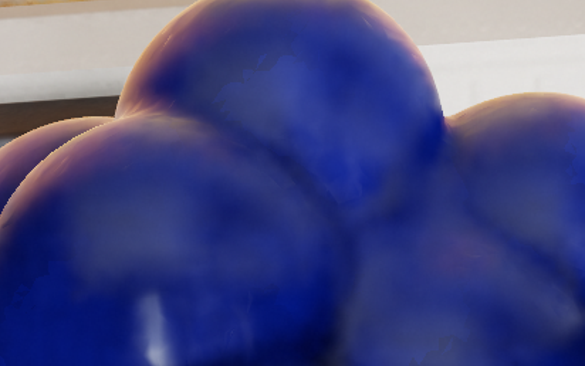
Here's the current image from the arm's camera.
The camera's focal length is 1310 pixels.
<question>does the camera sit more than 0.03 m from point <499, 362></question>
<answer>Yes.</answer>
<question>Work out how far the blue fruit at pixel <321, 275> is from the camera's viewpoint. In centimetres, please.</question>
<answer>7.1 cm.</answer>
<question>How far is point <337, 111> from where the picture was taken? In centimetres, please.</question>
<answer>7.3 cm.</answer>
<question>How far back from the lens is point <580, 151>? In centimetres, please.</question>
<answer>7.7 cm.</answer>
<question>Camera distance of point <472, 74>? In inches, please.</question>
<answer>7.7 in.</answer>
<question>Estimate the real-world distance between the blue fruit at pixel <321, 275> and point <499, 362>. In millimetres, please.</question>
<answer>11 mm.</answer>
